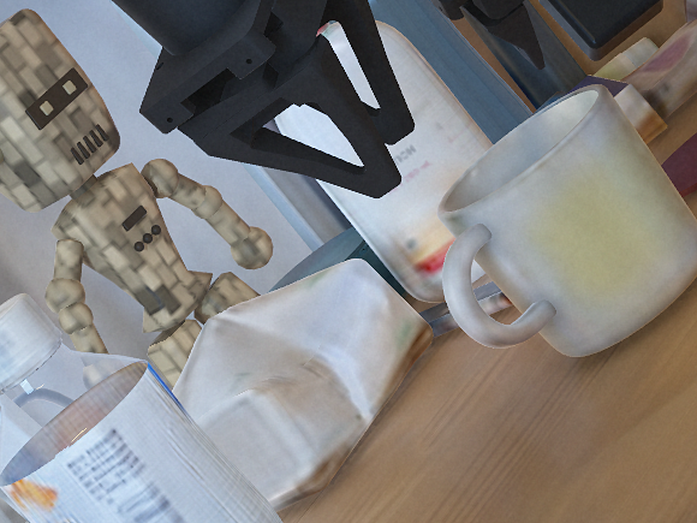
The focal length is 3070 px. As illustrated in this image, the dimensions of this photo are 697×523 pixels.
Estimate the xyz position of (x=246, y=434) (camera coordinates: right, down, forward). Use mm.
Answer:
(-45, 77, 1367)

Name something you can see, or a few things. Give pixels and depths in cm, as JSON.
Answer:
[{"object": "clear water bottle", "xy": [125, 511], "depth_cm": 92.2}, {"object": "mug", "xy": [550, 225], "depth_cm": 122.5}, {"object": "white pack", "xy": [291, 373], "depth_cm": 138.6}]

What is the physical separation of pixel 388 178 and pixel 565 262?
3.10 inches

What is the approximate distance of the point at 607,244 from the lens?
122.8 cm

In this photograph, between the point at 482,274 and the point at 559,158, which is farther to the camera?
the point at 482,274

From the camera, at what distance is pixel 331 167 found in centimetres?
122.2

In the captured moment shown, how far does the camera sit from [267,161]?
1.217m

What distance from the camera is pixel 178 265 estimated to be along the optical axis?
1504 millimetres

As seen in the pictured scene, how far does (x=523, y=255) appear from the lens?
1.234m

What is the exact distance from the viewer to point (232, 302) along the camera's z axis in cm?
150.8

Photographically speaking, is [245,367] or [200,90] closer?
[200,90]

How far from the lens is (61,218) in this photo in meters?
1.487

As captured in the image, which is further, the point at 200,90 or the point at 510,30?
the point at 510,30

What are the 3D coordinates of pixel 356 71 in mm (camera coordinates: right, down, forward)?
(4, -91, 1475)

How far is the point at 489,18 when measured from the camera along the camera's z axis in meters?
1.423

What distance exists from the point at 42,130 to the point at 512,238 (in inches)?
12.31

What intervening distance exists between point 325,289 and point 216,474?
0.498 meters

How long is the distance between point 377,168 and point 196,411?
21.0cm
